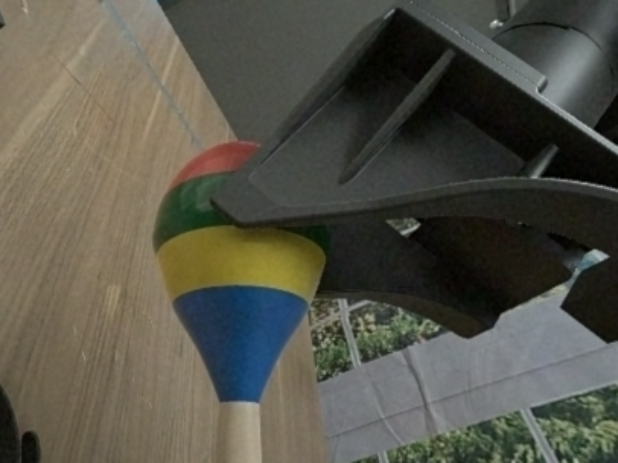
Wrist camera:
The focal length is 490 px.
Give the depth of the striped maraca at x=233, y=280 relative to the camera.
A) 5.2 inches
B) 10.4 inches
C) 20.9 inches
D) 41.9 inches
A)
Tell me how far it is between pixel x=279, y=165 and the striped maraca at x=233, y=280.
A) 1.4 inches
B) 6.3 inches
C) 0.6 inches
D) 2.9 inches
A)
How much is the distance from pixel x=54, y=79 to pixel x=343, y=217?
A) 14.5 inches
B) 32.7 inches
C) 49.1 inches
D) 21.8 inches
A)
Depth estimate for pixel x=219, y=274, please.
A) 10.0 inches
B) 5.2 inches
B)
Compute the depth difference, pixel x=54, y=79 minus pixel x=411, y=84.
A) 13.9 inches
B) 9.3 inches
B)
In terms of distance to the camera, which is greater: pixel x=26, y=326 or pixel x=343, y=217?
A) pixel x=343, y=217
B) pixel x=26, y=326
B)
